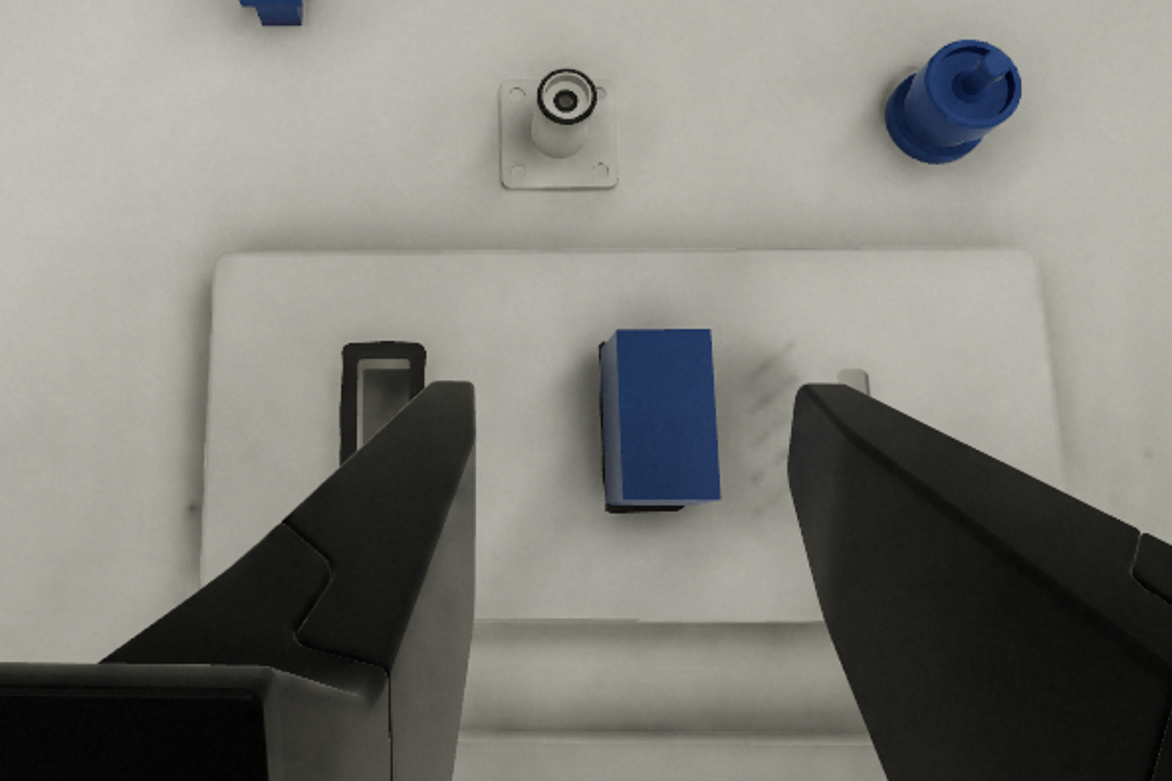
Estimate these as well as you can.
Prompt: How wide is the small blue stepped cylinder seen at [935, 131] from the gripper's point of view? [centimetres] Format: JSON
Response: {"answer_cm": 1.3}

Prompt: How far back from the lens is the small blue stepped cylinder seen at [935, 131]? [centimetres] Format: JSON
Response: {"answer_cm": 16.9}

